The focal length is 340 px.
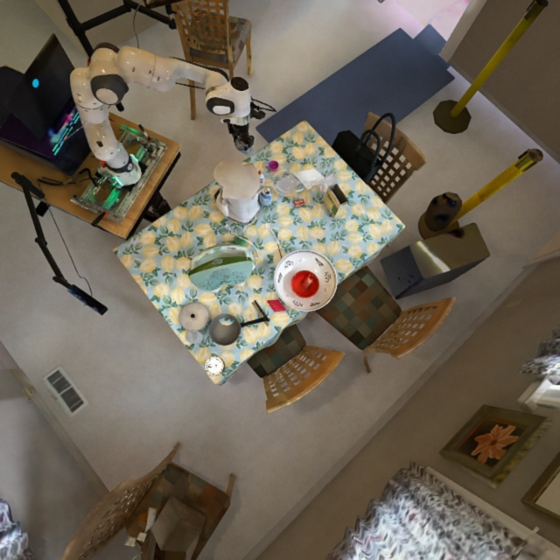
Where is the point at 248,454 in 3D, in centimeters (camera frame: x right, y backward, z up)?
(-21.7, -231.6, -118.6)

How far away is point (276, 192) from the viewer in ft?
6.409

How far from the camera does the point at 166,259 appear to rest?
1.823 m

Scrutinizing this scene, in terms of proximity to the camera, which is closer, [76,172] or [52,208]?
[76,172]

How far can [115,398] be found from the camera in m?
2.346

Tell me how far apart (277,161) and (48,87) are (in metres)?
1.138

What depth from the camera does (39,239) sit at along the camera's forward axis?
152.4 cm

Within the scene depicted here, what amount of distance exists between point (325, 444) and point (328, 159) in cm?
188.8

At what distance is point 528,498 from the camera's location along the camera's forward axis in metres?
1.049

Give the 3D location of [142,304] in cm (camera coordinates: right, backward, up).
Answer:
(-101.3, -250.6, -18.3)

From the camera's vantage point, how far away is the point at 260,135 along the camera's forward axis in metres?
2.899

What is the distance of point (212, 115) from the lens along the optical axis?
291.6 cm

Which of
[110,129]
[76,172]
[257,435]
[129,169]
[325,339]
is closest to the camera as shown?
[110,129]

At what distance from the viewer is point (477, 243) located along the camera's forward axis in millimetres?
2234

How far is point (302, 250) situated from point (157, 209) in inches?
36.20

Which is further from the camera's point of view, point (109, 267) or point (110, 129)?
point (109, 267)

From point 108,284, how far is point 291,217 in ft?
4.983
